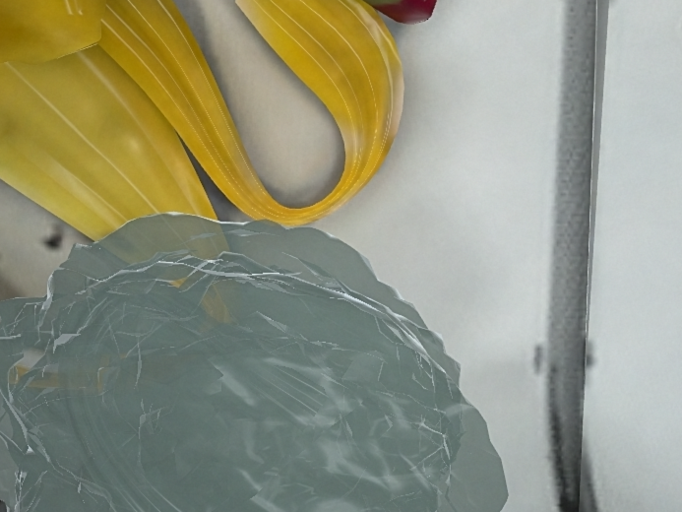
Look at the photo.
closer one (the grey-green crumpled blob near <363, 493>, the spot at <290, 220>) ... The grey-green crumpled blob near <363, 493>
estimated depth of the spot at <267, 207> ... 23.7 cm
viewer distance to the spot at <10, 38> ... 21.4 cm
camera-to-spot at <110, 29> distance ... 21.4 cm
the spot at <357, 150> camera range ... 23.7 cm
